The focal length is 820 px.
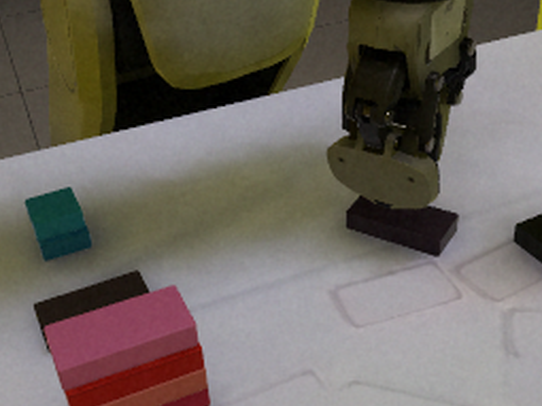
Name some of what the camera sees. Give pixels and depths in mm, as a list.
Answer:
- pink block (77,351): 333 mm
- red block (171,364): 348 mm

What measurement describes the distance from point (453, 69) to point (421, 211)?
3.47 inches

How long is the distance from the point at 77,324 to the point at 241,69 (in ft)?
1.267

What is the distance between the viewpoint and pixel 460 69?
441 mm

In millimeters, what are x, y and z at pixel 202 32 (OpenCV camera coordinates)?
(-54, -134, 646)

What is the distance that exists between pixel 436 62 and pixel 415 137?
1.50 inches

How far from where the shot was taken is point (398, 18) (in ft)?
1.244

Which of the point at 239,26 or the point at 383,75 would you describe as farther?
the point at 239,26

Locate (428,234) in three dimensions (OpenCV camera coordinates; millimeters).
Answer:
(89, 18, 467)

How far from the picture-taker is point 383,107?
0.393 m

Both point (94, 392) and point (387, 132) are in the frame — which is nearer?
point (94, 392)

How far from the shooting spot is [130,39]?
67.9 cm

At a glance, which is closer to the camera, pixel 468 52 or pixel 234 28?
pixel 468 52

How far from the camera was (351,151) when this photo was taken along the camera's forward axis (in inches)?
16.91

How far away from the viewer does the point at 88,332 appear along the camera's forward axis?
342 mm

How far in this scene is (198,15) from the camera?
2.076ft

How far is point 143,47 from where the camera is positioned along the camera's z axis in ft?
2.267

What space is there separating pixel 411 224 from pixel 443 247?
22 mm
